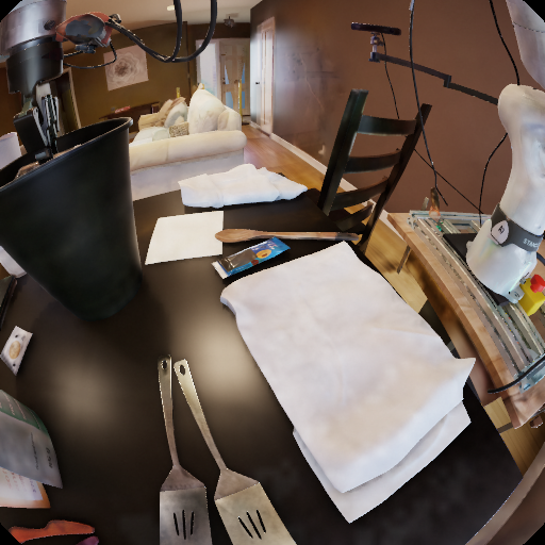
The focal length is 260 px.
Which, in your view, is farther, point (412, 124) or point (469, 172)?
point (469, 172)

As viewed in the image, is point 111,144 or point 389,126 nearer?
point 111,144

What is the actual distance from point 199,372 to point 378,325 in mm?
259

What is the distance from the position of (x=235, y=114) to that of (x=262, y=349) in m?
1.98

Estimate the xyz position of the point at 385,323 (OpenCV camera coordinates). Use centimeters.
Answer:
(16.9, 7.5, 34.9)

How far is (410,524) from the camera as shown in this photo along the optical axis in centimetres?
15.6

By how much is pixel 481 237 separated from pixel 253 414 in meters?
0.52

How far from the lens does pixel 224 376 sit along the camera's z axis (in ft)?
1.01

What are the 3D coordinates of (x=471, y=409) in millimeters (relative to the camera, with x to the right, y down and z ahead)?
(286, 197, 251)

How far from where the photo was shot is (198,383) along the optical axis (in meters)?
0.30

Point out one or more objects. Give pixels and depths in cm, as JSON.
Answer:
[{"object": "black chair", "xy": [353, 117], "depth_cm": 50.8}, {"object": "wooden spoon", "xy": [237, 236], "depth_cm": 51.4}, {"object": "white napkin", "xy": [165, 244], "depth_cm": 49.9}, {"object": "large white cloth", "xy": [342, 333], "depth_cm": 33.5}, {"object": "black bin", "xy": [63, 202], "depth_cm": 20.0}, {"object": "slotted metal spatula", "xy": [178, 499], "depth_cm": 18.2}]

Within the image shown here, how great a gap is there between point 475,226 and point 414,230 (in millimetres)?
226

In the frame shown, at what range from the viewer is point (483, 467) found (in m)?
0.18

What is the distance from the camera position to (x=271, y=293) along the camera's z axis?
389 mm

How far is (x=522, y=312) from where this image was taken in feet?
1.10

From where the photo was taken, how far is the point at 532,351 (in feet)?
0.91

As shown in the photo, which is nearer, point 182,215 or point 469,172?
point 182,215

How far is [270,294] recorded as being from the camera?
0.39m
